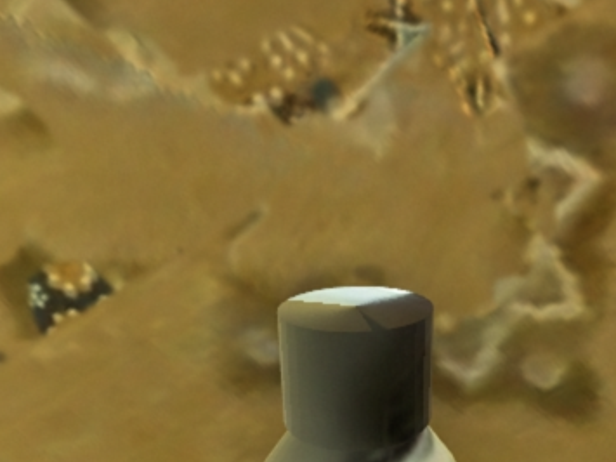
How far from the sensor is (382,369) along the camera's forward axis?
0.257 ft

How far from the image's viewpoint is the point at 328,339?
0.078 metres

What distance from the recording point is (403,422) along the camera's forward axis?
8.1cm

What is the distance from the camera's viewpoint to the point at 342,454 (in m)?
0.082

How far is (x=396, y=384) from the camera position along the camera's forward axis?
0.079m

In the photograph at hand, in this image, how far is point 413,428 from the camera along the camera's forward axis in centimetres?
8.2

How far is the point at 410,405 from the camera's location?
0.266 ft
